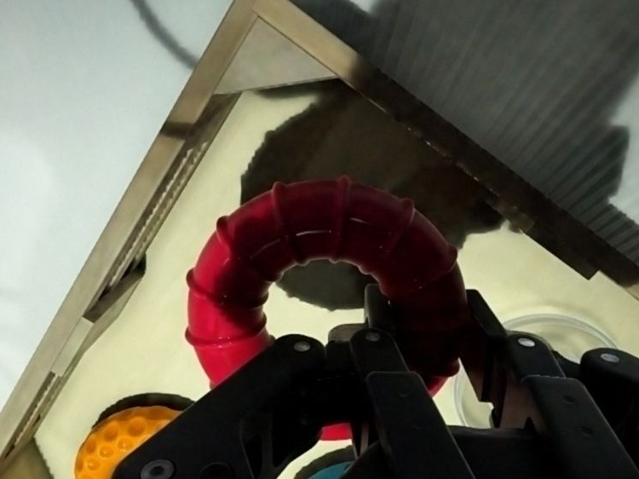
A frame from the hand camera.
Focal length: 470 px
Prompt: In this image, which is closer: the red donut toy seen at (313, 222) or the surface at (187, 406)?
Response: the red donut toy seen at (313, 222)

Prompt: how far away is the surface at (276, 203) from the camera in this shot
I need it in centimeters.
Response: roughly 13.6 cm

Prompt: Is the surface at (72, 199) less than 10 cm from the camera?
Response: no

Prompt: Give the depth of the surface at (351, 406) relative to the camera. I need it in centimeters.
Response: roughly 12.0 cm

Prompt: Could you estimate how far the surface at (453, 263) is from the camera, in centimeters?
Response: roughly 14.1 cm

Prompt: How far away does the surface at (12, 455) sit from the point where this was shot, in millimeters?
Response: roughly 235 mm

